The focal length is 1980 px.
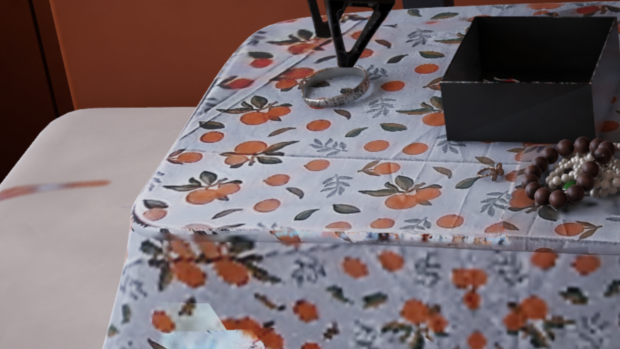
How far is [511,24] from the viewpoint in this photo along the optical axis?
1.786 m

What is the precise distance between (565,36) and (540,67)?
0.040 metres

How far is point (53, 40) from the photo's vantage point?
3152 millimetres

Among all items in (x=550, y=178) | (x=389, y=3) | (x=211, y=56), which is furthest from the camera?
(x=211, y=56)

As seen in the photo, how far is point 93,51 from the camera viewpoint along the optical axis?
2561mm

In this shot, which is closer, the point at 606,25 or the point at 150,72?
the point at 606,25

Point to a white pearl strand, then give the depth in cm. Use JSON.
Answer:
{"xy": [615, 187], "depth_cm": 159.4}

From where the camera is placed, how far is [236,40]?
2.498 metres

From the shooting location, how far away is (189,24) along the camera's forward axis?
2.504 metres

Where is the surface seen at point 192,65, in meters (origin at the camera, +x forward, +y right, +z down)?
(2.533, -0.150, -0.139)

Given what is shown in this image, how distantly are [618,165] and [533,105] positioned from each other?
3.73 inches

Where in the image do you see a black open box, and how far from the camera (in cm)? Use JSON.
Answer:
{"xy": [571, 108], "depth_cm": 166.3}

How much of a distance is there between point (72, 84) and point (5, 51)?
621mm

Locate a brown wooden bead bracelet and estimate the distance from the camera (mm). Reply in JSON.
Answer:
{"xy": [542, 164], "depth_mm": 1634}

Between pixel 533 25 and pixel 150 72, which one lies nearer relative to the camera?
pixel 533 25

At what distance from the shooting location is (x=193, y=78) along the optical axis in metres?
2.542

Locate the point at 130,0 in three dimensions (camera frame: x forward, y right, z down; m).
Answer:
(2.508, -0.228, -0.221)

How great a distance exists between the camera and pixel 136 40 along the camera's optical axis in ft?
8.319

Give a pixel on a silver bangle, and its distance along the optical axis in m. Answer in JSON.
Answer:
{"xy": [323, 103], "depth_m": 1.808}

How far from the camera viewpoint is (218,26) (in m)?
2.494

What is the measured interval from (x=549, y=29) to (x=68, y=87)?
1.536m
